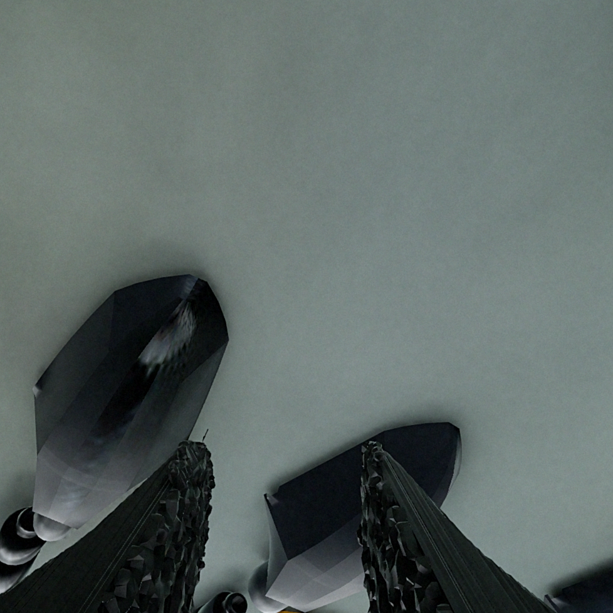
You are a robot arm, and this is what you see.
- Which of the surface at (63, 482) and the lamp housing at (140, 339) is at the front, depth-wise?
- The lamp housing at (140, 339).
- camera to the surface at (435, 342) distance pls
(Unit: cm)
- Roughly 12.1 centimeters.
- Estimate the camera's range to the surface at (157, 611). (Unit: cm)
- Roughly 6.3 centimeters.
